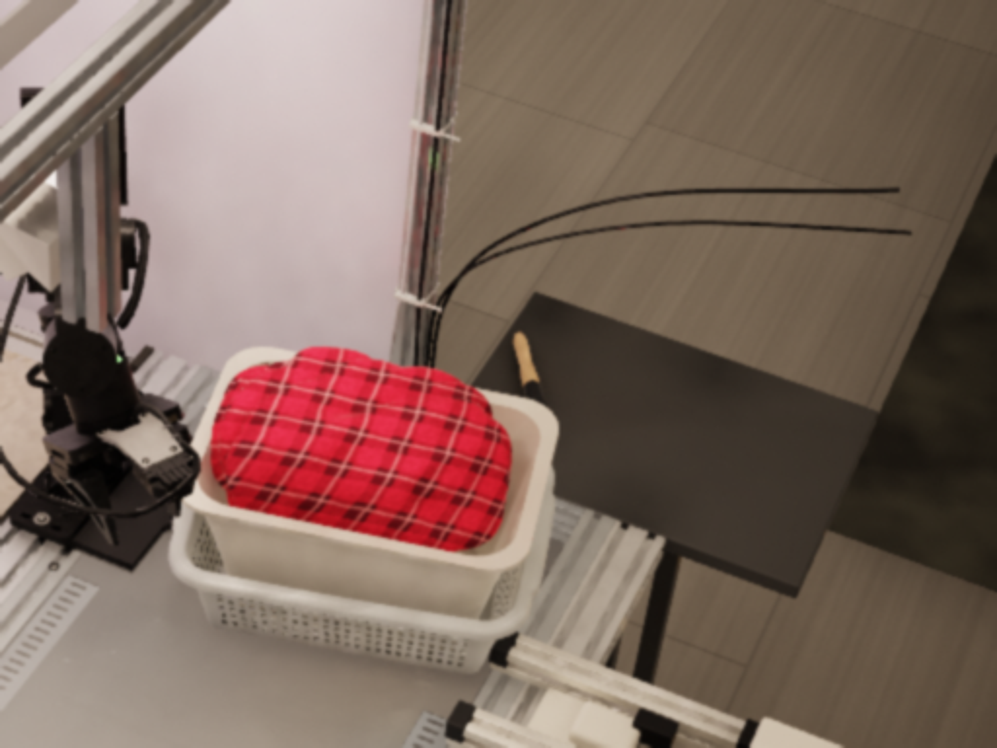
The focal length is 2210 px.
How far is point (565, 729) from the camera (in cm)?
205.6
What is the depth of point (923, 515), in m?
3.44
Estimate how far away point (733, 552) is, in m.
2.28
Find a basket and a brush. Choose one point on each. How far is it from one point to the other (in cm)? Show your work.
Basket: at (406, 556), depth ≈ 198.0 cm
Brush: at (524, 359), depth ≈ 244.8 cm
Gap across the image ≈ 21.2 cm
Depth gap = 244.8 − 198.0 = 46.8 cm
Straight-line distance = √(gap across the image² + depth gap²) = √(21.2² + 46.8²) = 51.4 cm
